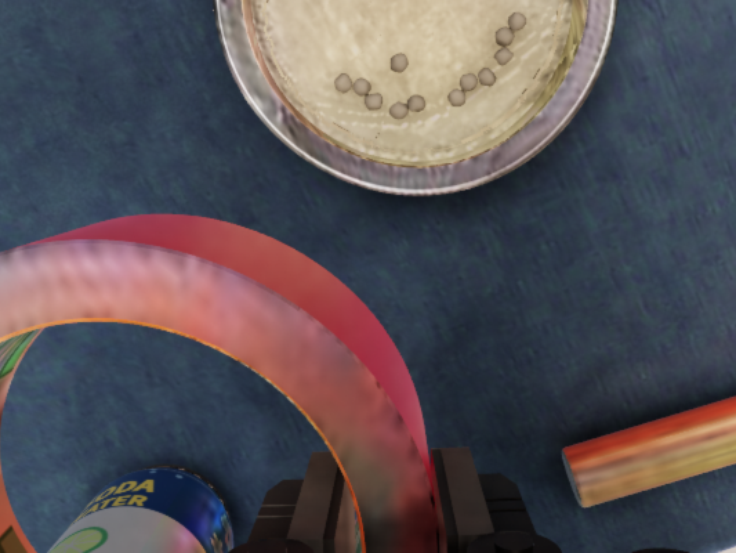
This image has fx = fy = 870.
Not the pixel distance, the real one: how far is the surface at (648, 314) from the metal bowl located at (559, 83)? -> 10.9cm.
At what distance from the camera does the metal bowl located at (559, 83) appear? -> 29.8cm.
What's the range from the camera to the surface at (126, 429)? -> 36.5cm.
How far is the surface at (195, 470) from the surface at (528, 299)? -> 15.7cm.
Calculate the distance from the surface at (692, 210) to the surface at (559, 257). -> 5.6cm.
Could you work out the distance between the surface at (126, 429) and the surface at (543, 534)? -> 18.2cm.
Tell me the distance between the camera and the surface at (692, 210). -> 34.5cm.
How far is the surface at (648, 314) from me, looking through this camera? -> 35.2cm.
